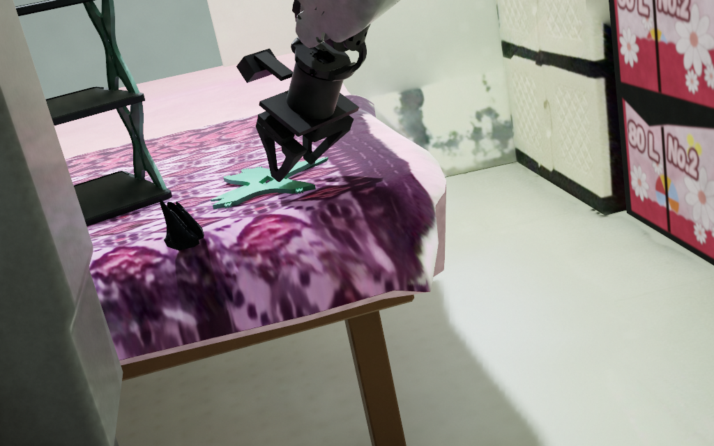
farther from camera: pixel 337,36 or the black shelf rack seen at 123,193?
The black shelf rack seen at 123,193
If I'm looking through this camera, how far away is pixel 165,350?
90.8 cm
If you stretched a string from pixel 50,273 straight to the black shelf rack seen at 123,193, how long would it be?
56.9 cm
